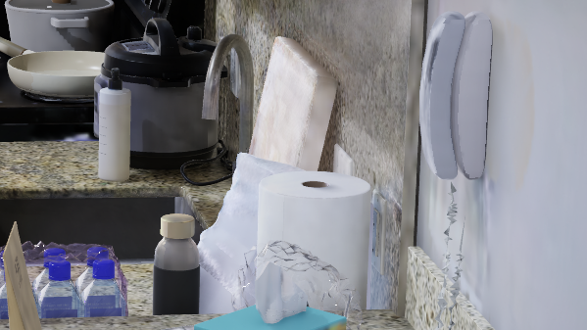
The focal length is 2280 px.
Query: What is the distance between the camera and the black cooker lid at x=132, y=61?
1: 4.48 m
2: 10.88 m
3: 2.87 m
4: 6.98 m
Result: 1
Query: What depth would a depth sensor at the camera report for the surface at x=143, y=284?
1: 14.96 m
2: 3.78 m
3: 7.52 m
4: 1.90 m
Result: 2
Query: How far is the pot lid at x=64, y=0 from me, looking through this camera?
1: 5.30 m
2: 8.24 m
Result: 1
